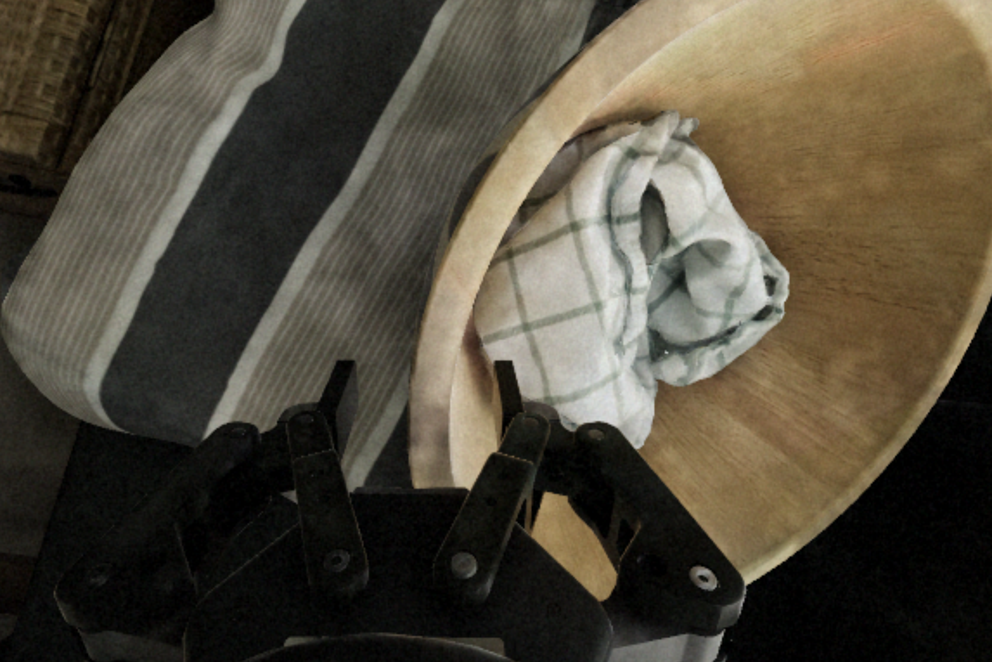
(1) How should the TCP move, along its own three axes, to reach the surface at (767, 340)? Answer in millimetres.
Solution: right by 217 mm, down by 42 mm and forward by 114 mm
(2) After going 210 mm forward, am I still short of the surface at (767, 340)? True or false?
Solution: false
